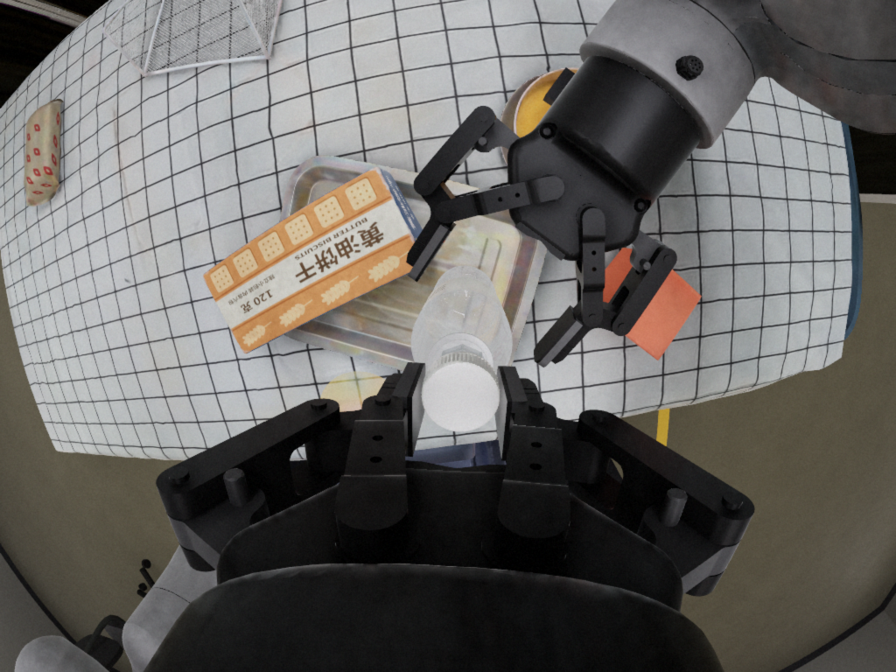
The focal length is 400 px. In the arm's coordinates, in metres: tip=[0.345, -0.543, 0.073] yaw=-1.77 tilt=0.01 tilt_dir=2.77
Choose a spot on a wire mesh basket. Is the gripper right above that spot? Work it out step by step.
Wire mesh basket: pixel (273, 28)
Spot straight below the gripper: (461, 368)
Offset right in the image ≈ -0.206 m
Offset up in the image ≈ 0.288 m
Image right, in the arm's axes = (cos(yaw), sin(yaw)) = (cos(-1.77), sin(-1.77)) = (-0.198, -0.980)
Image up, in the arm's axes = (-sin(yaw), cos(yaw)) = (0.980, -0.198)
Move = offset right × image right + offset up × image up = -0.206 × (-0.198, -0.980) + 0.288 × (0.980, -0.198) = (0.323, 0.145) m
New position = tip + move = (0.345, -0.543) + (0.323, 0.145) = (0.668, -0.398) m
Distance to move = √(0.323² + 0.145²) = 0.354 m
Lined up (within 0.02 m)? 0.354 ≥ 0.02, so no
